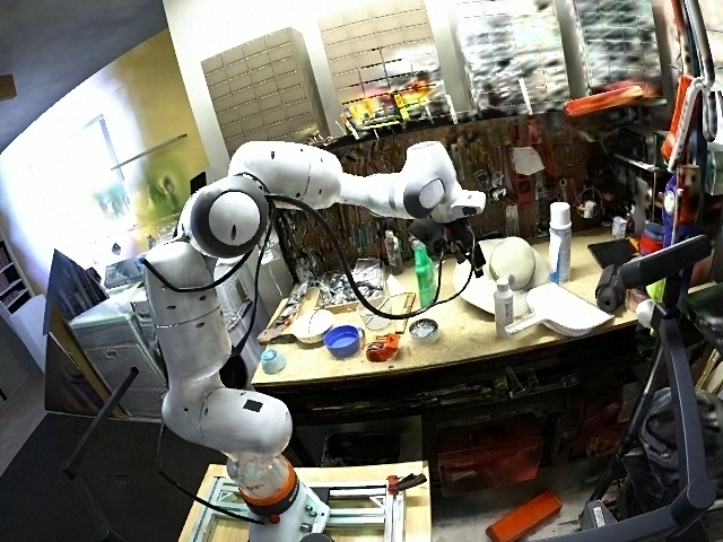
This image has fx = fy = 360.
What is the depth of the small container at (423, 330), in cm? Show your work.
Real span ≈ 8.3 cm
Edges: (410, 333), (438, 329)
Span in pixels = sqrt((438 - 410)^2 + (333 - 329)^2) = 28 px
Depth = focal length * real span / span in pixels = 360 * 8.3 / 28 = 106.7 cm
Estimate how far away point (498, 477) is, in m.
1.145
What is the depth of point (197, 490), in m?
1.668
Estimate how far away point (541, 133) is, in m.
1.173
